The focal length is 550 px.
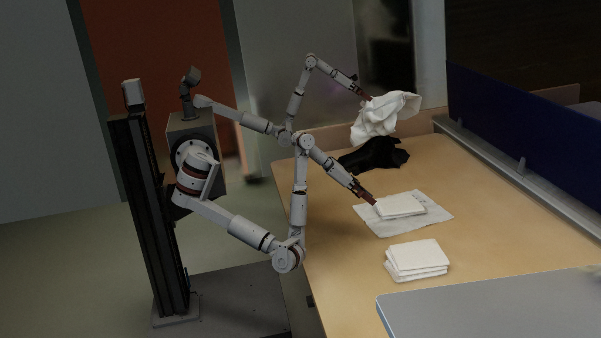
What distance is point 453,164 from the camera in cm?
249.8

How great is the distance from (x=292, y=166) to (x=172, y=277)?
2.767 feet

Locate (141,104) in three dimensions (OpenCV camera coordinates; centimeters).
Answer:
(-56.9, -22.9, 196.6)

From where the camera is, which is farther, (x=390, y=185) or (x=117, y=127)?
(x=390, y=185)

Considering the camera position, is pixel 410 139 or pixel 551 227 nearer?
pixel 551 227

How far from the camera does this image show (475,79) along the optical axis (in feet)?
8.012

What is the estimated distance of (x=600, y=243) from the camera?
1.744 m

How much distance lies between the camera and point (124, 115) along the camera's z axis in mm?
1997

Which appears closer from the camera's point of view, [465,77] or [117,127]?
[117,127]

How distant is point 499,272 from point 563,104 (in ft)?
5.963

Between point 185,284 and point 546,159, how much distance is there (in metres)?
1.515

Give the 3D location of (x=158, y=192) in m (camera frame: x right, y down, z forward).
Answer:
(-0.525, 0.088, 2.041)

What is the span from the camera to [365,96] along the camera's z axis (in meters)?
2.469

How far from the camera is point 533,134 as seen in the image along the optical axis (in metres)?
2.053

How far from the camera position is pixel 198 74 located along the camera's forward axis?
1.949 meters

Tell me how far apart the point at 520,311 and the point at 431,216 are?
3.241 ft

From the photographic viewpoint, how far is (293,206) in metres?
1.654
